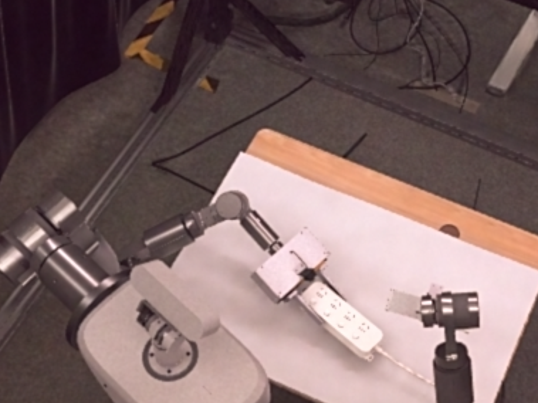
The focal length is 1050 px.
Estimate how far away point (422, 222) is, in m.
2.537
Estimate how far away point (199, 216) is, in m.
2.305
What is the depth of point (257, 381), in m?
1.692
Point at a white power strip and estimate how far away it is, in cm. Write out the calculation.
Position in the image: (331, 305)
Endpoints: (303, 289), (380, 352)
Apparent size = √((380 − 303)² + (352 − 289)²) = 99 px
True size ≈ 22.3 cm
Depth = focal length × true size / apparent size = 1050 × 22.3 / 99 = 236.5 cm
